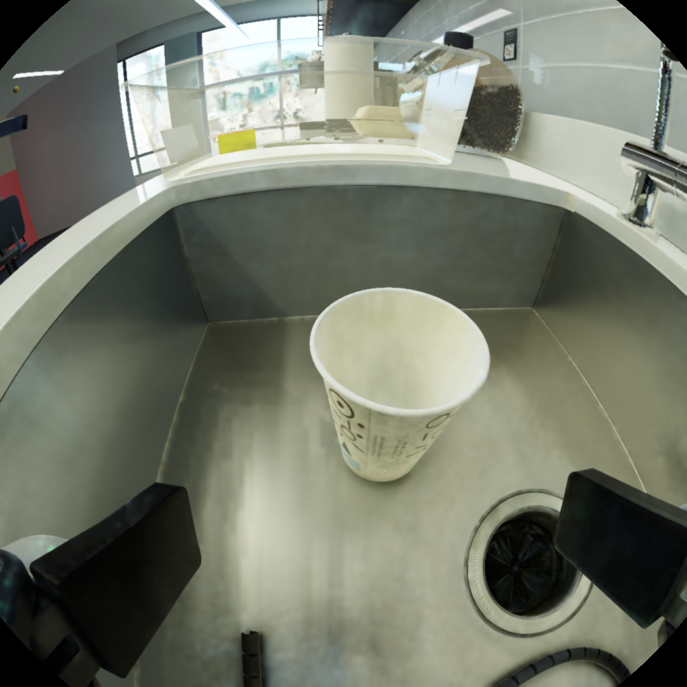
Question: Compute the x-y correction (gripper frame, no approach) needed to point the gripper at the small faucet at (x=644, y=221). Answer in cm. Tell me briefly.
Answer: Move the gripper 27.7 centimetres right and 15.9 centimetres up.

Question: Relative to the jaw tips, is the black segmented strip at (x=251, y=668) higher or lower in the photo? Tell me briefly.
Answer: In the photo, the black segmented strip at (x=251, y=668) appears lower than the jaw tips.

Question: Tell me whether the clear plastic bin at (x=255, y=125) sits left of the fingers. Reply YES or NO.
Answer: YES

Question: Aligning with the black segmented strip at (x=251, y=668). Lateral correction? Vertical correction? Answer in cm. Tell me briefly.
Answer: Roughly 6.1 centimetres left and 14.1 centimetres down.

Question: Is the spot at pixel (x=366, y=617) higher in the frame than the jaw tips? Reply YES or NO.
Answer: NO.

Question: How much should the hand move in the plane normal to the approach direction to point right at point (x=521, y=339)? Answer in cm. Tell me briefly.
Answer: You'd move 19.5 centimetres right and 5.1 centimetres up.

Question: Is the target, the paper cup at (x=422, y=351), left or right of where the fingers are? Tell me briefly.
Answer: Hmm, right.

